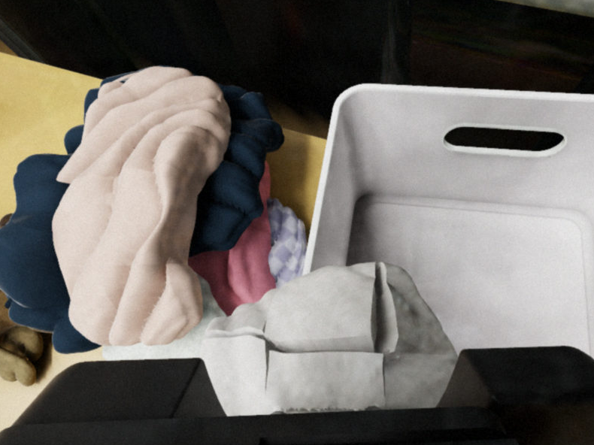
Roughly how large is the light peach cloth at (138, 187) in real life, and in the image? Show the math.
Actual size ≈ 24.5 cm
Opposite edges: (114, 345), (157, 66)
Size in pixels = √((157 − 114)² + (345 − 66)²) = 282 px
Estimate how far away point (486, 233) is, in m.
0.400
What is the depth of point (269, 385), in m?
0.136
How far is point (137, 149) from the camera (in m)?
0.271
